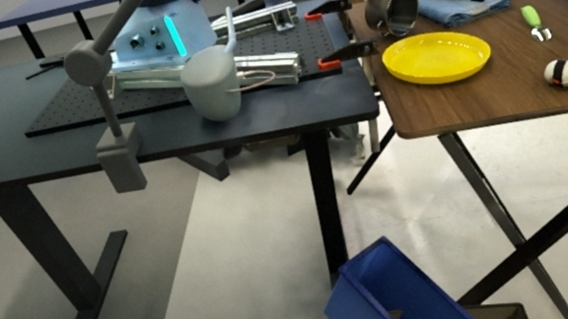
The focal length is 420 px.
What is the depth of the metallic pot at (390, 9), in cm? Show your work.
True size: about 11.5 cm
Opposite edges: (364, 14), (418, 9)
Size in pixels = sqrt((418 - 364)^2 + (14 - 9)^2) = 54 px
Depth = focal length * true size / size in pixels = 420 * 11.5 / 54 = 89.4 cm
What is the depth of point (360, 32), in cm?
97.3
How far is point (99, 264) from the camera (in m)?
1.481
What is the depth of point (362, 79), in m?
0.728
